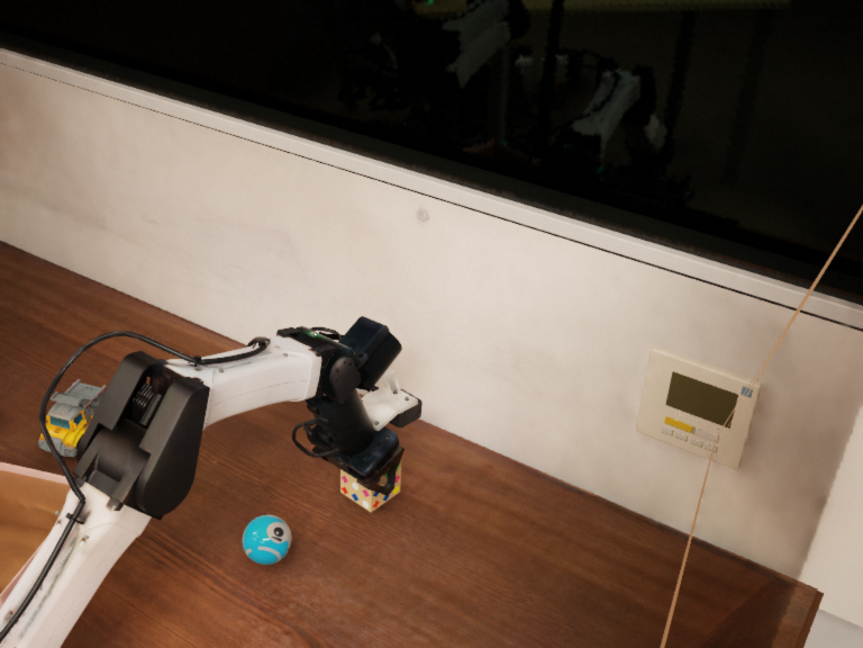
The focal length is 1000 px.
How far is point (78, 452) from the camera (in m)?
0.914
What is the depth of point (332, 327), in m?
1.484
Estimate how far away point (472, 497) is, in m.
1.334
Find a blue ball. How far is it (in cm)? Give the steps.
Location: (274, 543)
Edge pixels: (242, 540), (291, 540)
Apparent span = 291 - 242 = 49 px
Actual span ≈ 5.8 cm
Depth = focal length × actual span / apparent span = 1000 × 5.8 / 49 = 118.4 cm
